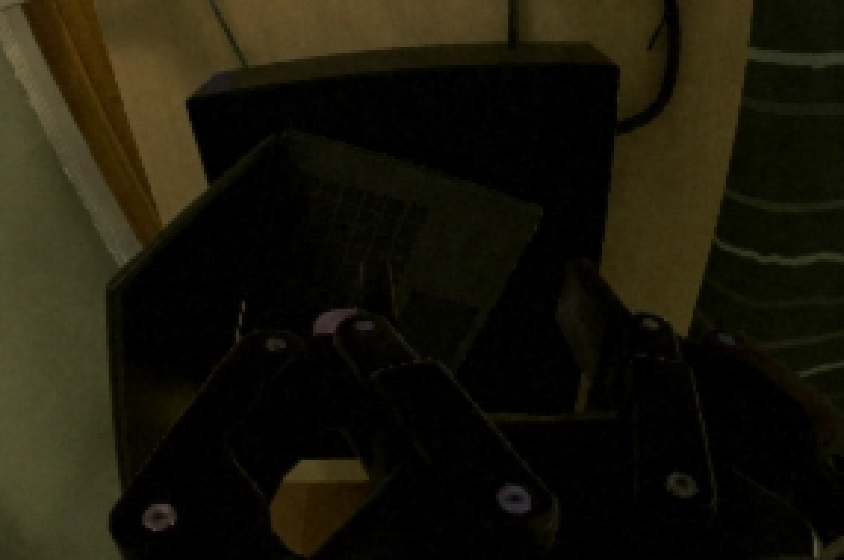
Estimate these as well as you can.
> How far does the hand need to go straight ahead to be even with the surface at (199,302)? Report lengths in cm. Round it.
That'd be 21 cm.
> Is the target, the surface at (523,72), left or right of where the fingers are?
That's right.
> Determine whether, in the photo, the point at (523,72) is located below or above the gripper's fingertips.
In the photo, the point at (523,72) is above the gripper's fingertips.
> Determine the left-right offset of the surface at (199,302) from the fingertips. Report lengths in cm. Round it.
For the surface at (199,302): 15 cm left.
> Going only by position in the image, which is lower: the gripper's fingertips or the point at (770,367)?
The point at (770,367) is lower in the image.
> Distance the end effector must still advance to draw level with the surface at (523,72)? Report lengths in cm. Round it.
30 cm more.
